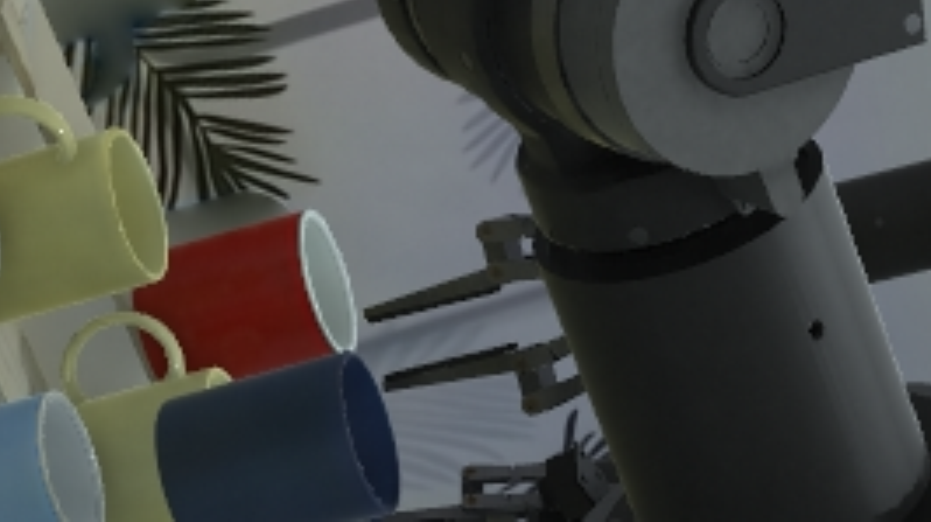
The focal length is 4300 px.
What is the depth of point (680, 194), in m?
1.396
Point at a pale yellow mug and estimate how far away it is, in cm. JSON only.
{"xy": [89, 183], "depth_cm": 212.0}
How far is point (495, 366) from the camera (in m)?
2.007
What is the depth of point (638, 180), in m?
1.396
